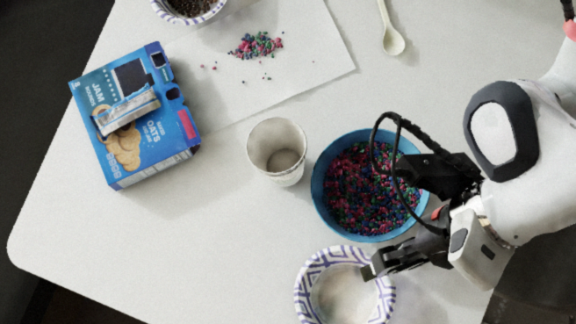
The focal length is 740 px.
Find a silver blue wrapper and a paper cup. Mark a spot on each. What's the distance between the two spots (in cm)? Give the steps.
Silver blue wrapper: at (135, 105), depth ≈ 119.5 cm
Paper cup: at (284, 140), depth ≈ 115.1 cm
Difference across the image ≈ 24.8 cm
Depth difference = 119.5 − 115.1 = 4.4 cm
Total distance = √(difference across the image² + depth difference²) = √(24.8² + 4.4²) = 25.2 cm
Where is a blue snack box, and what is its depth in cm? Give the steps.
Pixel: (146, 154)
Edge pixels: (113, 61), (158, 171)
Size in the image = √((158 − 113)² + (171 − 61)²) = 119 px
Actual size ≈ 20.2 cm
Depth = focal length × actual size ÷ size in the image = 740 × 20.2 ÷ 119 = 125.6 cm
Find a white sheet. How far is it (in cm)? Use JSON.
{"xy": [295, 75], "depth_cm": 121.0}
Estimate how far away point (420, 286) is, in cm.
112.0
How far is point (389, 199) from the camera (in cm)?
111.9
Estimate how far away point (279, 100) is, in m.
1.206
